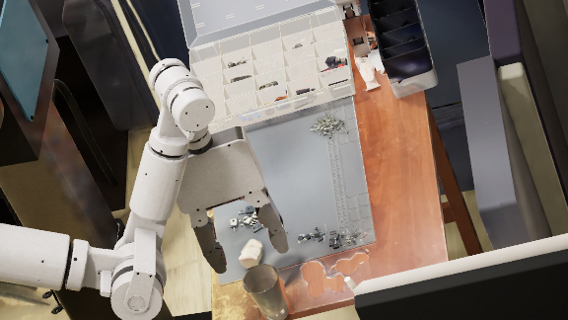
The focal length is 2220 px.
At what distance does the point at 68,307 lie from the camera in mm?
4300

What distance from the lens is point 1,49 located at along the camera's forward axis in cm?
380.1

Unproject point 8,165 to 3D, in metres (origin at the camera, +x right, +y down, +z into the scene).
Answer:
(-0.485, 0.010, 3.912)

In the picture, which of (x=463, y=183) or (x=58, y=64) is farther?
(x=58, y=64)

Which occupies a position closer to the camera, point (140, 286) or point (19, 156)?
point (140, 286)

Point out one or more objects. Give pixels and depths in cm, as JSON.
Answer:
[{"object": "flared cylinder", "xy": [266, 299], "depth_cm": 399.7}, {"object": "large white sheet", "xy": [381, 282], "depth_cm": 370.4}]

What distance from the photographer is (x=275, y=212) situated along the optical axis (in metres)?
3.872

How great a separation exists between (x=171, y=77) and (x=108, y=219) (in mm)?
723

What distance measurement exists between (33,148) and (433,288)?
2.471ft

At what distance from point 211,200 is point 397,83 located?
2.147 feet

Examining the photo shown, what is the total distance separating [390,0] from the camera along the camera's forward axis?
4451 millimetres

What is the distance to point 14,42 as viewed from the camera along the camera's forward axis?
386.4 centimetres

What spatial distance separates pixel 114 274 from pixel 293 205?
654mm

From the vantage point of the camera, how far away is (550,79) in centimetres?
470.6

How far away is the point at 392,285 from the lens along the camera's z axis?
12.152 ft

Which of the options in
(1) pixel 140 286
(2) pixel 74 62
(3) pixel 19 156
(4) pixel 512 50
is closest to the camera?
(1) pixel 140 286

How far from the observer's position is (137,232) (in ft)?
12.159

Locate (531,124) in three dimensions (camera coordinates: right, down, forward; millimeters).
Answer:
(478, -68, 4297)
